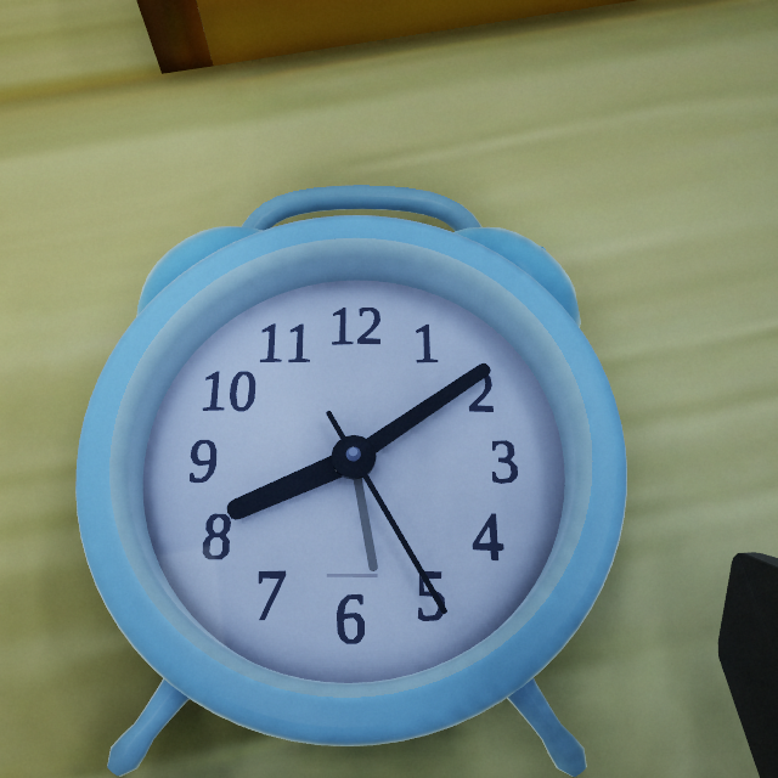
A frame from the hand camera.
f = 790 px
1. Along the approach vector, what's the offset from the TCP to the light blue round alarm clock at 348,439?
Approx. 3.5 centimeters.
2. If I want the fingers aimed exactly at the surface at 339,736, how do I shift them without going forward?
Go 0.1 centimeters left and 2.3 centimeters down.
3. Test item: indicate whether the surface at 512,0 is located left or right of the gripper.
Right!
